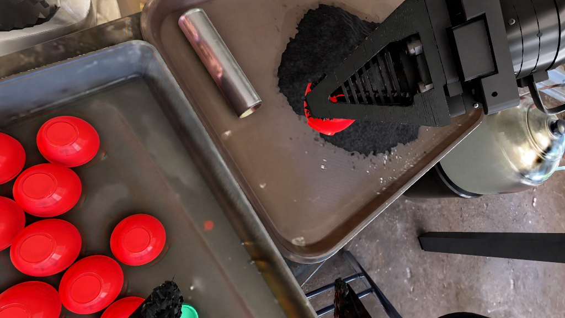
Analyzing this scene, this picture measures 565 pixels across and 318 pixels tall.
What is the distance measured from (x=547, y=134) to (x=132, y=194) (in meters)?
0.701

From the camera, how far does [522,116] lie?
22.42 inches

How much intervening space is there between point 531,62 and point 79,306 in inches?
12.33

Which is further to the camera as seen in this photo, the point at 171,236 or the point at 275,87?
the point at 275,87

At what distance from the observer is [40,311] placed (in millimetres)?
197

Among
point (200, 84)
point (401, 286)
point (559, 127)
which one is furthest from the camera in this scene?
point (401, 286)

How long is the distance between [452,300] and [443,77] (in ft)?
3.065

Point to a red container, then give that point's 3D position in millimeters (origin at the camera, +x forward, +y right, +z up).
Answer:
[53, 137], at (218, -170, 16)

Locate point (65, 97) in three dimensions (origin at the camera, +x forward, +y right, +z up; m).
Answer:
(0.245, -0.180, 0.051)

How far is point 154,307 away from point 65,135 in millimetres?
195

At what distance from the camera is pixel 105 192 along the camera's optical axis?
24.5cm

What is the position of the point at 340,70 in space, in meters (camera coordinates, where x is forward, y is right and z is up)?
(0.173, 0.034, 0.052)

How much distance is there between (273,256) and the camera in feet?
0.838

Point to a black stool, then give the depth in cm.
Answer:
[366,280], 68.1 cm

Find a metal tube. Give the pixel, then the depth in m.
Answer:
(207,50), 0.280 m

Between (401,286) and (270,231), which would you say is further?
(401,286)

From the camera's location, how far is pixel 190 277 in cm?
25.5

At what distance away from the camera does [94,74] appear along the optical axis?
0.804ft

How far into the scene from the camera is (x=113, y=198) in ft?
0.808

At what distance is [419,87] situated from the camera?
0.507 ft
